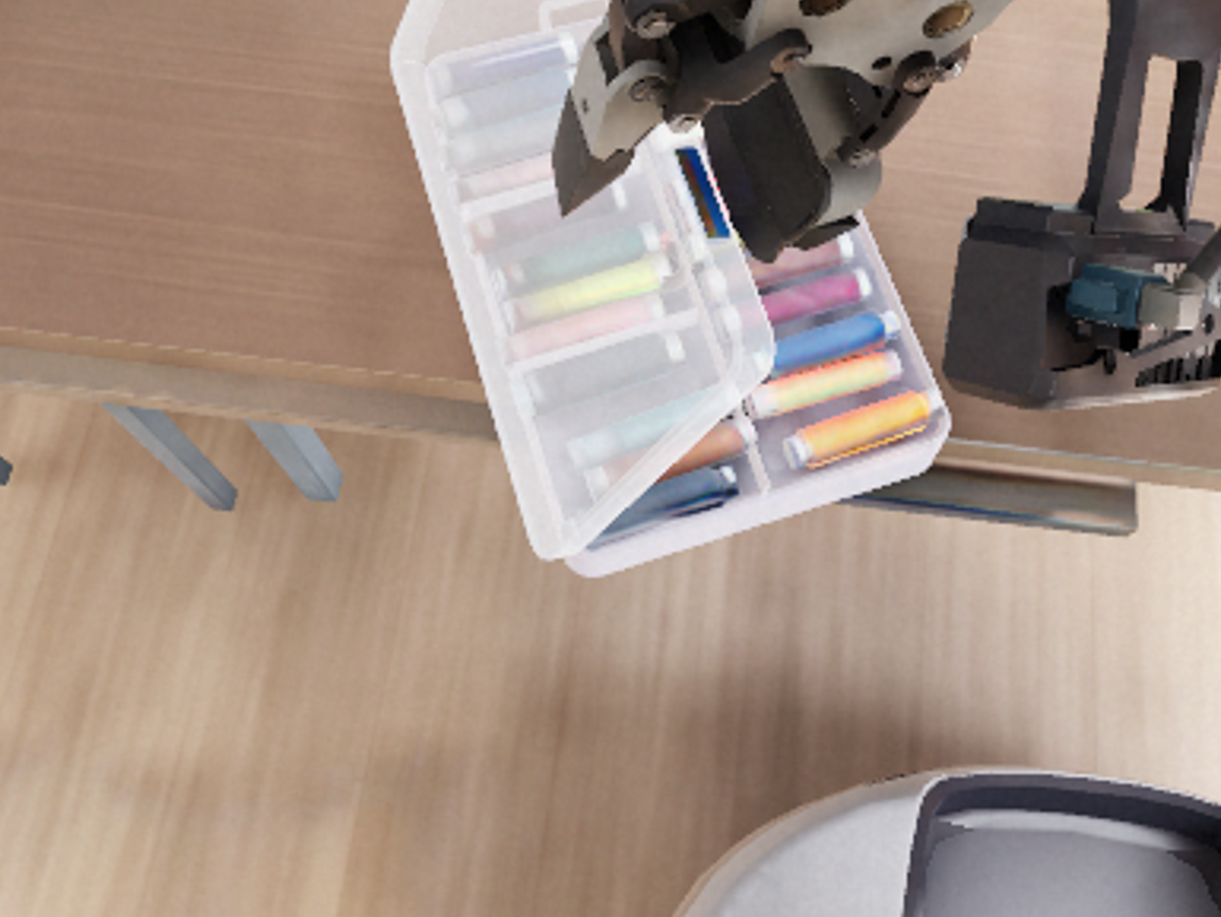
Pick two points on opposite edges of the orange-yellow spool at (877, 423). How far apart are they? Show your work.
True size ≈ 6.5 cm
Edge pixels: (786, 455), (941, 401)
Size in pixels = √((941 − 786)² + (455 − 401)²) = 164 px
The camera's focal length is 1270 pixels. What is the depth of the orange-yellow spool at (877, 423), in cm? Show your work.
Depth = focal length × true size ÷ size in pixels = 1270 × 6.5 ÷ 164 = 50.3 cm
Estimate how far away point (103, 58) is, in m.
0.574
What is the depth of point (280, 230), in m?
0.547
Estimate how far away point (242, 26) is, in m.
0.586
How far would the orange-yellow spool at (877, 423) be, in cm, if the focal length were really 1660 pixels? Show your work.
Depth = focal length × true size ÷ size in pixels = 1660 × 6.5 ÷ 164 = 65.8 cm
